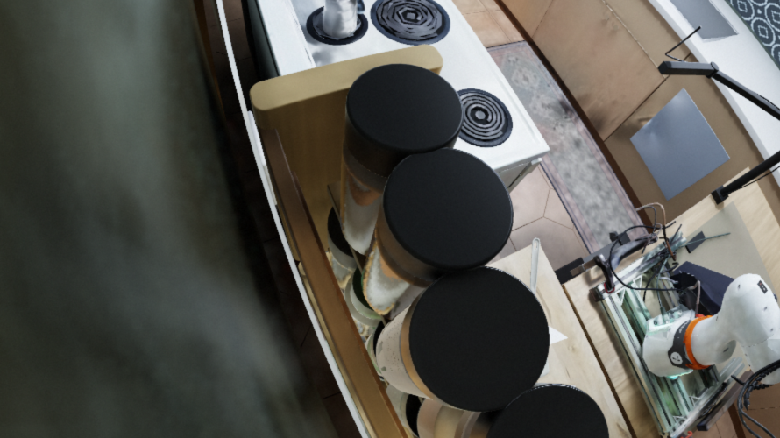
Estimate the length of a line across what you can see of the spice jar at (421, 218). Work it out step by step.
Real size: about 3.9 cm
Endpoints: (393, 169), (452, 272)
Apparent size = sqrt((452 - 393)^2 + (272 - 169)^2) = 119 px
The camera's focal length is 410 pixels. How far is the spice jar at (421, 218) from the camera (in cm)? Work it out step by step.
Distance from the camera = focal length * real size / apparent size = 410 * 3.9 / 119 = 13.4 cm
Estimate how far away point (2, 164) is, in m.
0.104
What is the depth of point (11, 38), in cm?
11.6
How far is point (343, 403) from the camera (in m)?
1.512
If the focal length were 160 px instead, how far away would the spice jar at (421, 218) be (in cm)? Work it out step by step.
Distance from the camera = focal length * real size / apparent size = 160 * 3.9 / 119 = 5.2 cm
